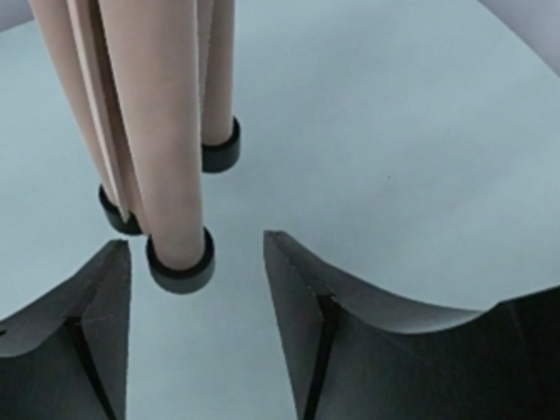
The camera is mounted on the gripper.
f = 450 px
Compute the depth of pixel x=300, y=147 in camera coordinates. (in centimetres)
Roughly 27.1 cm

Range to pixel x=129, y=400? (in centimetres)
Roughly 19.2 cm

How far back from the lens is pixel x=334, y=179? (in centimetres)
Roughly 26.2 cm

